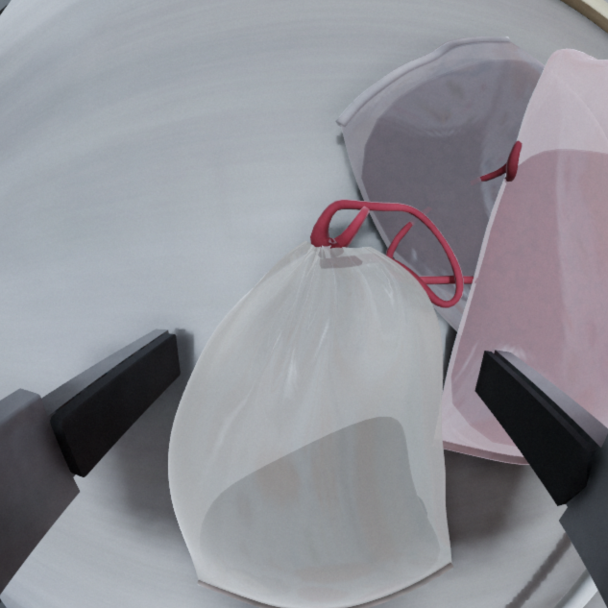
* **forward reach from the jaw tips to point x=81, y=172:** 1.1 inches
* **lateral correction for point x=241, y=210:** left
* **range to point x=180, y=385 from gripper tips:** 2.0 inches
* **gripper-frame vertical shift to point x=81, y=172:** up: 2.5 inches
* **point x=241, y=210 forward distance from tips along the approach axis:** 0.9 inches
* **side shift to align with point x=81, y=172:** left: 3.9 inches
